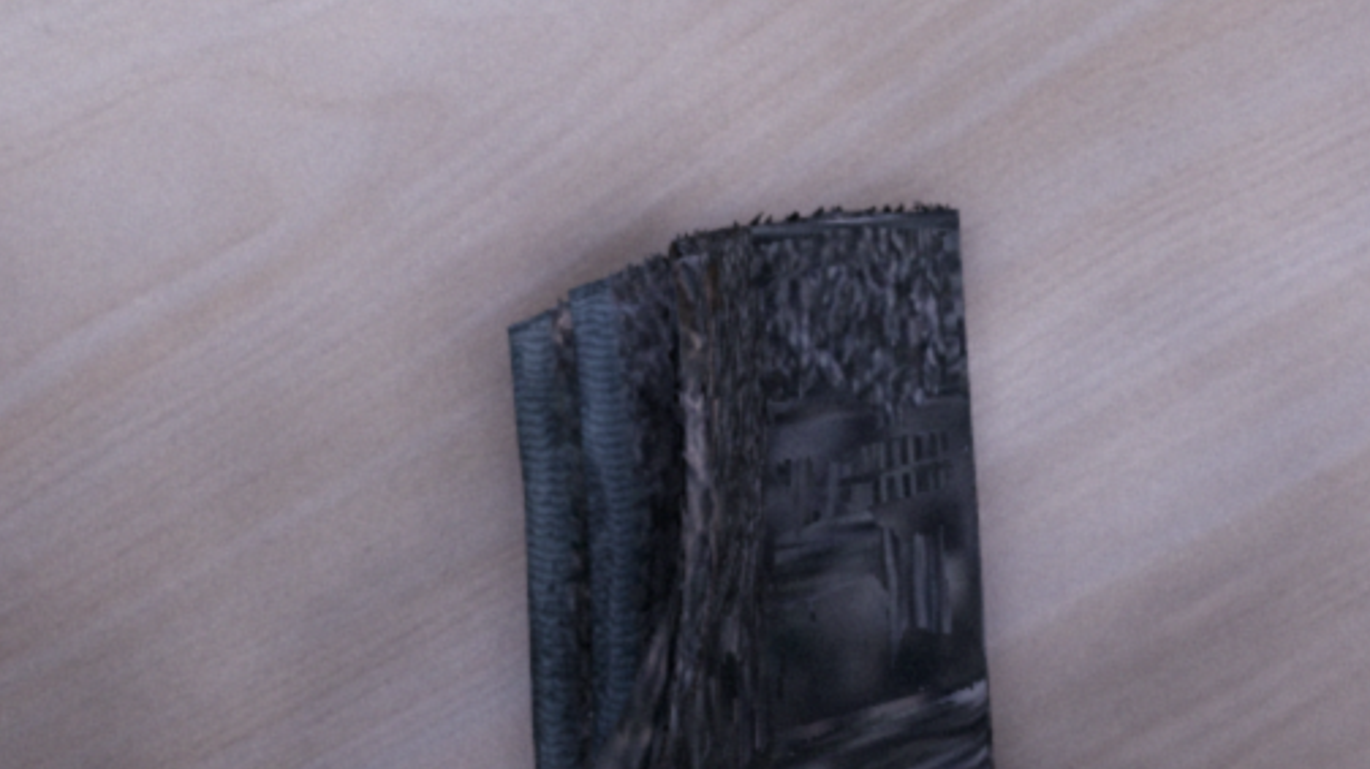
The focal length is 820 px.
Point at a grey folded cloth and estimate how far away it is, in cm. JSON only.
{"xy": [814, 389], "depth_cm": 11.9}
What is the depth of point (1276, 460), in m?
0.14
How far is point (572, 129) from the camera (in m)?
0.14
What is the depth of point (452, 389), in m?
0.14
